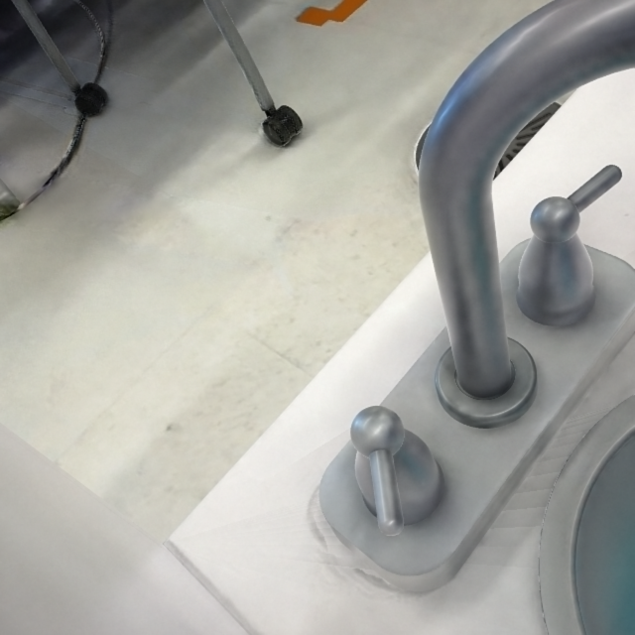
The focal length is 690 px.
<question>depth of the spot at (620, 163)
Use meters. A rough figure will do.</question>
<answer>0.33 metres</answer>
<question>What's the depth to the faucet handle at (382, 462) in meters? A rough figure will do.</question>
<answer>0.21 metres</answer>
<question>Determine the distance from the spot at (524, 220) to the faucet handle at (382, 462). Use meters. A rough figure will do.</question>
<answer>0.17 metres</answer>
